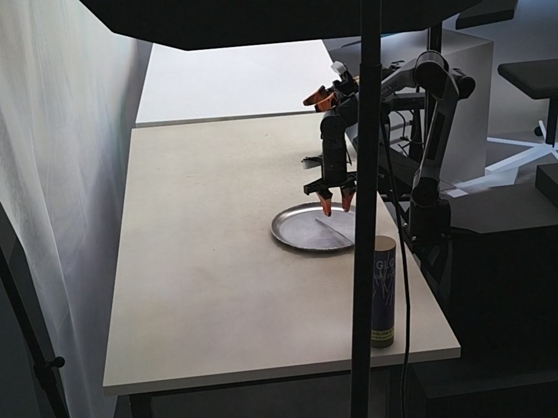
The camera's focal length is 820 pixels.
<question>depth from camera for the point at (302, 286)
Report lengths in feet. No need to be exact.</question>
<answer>6 feet.</answer>
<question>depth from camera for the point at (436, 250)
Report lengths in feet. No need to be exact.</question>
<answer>8 feet.</answer>
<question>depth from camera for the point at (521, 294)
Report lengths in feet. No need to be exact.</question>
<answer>8 feet.</answer>
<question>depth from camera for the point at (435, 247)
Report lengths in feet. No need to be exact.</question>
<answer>8 feet.</answer>
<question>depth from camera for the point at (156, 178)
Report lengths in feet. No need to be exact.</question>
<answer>8 feet.</answer>
